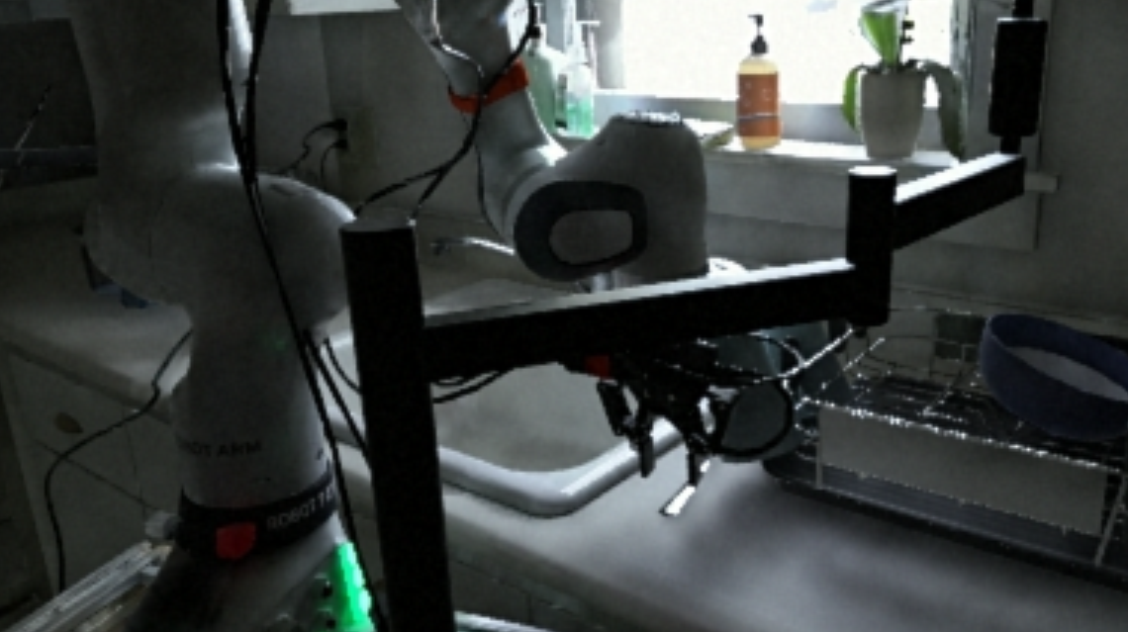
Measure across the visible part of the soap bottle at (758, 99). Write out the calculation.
Real size ~ 12.6 cm
Edges: (758, 54), (758, 148)
Size in pixels = 148 - 54 = 94 px
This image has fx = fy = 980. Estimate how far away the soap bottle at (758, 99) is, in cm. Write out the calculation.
Depth = focal length * real size / size in pixels = 980 * 12.6 / 94 = 131.4 cm
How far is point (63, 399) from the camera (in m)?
1.54
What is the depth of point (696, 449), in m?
0.91
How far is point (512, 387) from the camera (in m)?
1.52
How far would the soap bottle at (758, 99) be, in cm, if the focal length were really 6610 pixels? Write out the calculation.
Depth = focal length * real size / size in pixels = 6610 * 12.6 / 94 = 886.0 cm
